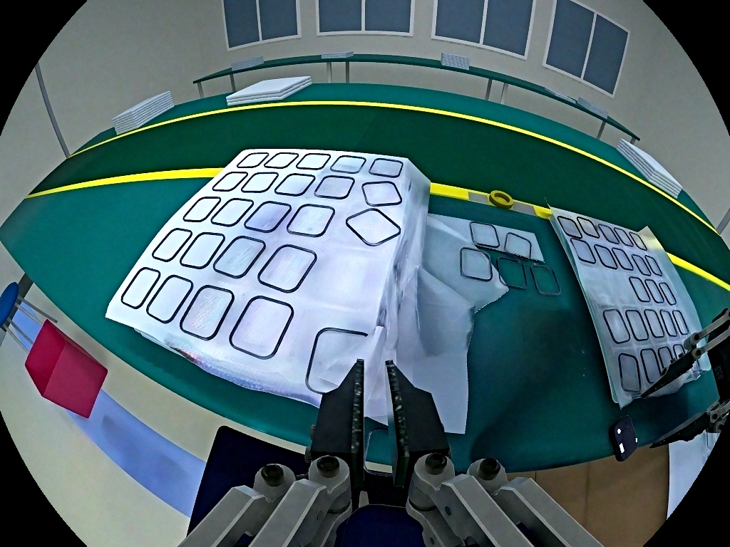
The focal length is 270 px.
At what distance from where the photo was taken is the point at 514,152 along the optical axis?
0.50m

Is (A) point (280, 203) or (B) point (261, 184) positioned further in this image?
(B) point (261, 184)

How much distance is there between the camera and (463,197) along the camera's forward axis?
35.9 centimetres

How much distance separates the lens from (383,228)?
0.23m

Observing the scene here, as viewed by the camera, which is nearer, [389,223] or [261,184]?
[389,223]

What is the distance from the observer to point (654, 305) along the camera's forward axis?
214 mm

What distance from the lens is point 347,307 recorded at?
179 mm

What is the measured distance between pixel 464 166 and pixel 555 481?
2.505ft

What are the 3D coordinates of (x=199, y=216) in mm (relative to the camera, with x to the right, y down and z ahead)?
(-176, -61, 246)

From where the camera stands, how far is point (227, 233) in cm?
22.7

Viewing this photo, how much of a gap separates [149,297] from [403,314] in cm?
22.1

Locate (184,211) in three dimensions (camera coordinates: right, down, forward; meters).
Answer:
(-0.205, -0.070, 0.253)

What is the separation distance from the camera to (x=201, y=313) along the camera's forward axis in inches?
6.77

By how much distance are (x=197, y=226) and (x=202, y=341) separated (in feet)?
0.45

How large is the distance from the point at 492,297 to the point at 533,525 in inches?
9.42

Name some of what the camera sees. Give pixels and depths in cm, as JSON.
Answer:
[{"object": "white rectangular sheet", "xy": [599, 277], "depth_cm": 24.6}]

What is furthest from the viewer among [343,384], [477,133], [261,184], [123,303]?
[477,133]

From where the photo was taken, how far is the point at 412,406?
0.255 ft
